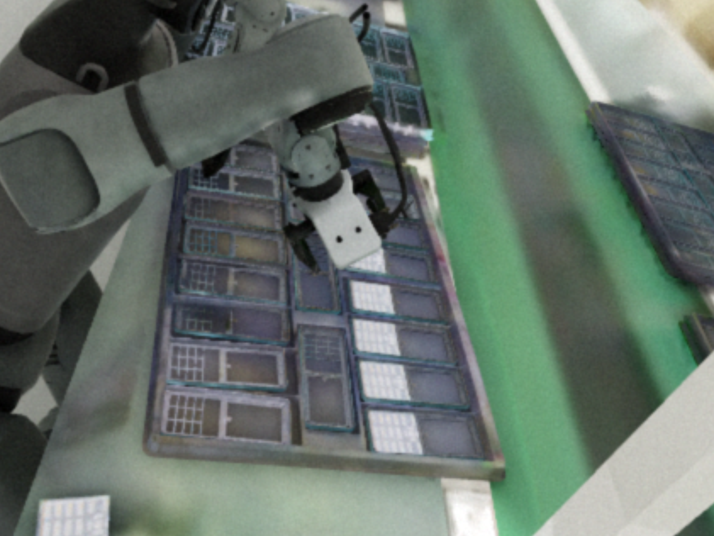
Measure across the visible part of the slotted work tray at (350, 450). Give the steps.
Real size: about 37.9 cm
Opposite edges: (157, 301), (464, 323)
Size in the image = sqrt((464 - 157)^2 + (323 - 301)^2) = 308 px
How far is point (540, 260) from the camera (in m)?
1.083
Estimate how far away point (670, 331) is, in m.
1.036
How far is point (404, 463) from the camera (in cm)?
71.4
